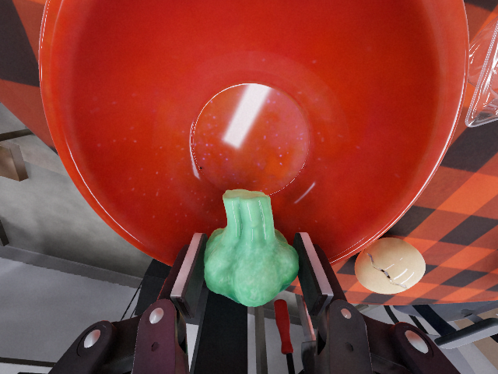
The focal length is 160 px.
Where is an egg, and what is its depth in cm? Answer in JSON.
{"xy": [373, 284], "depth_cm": 15.6}
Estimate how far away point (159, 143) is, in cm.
10.2
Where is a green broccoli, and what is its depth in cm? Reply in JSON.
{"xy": [261, 258], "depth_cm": 7.5}
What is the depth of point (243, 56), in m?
0.08
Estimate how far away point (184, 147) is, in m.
0.12
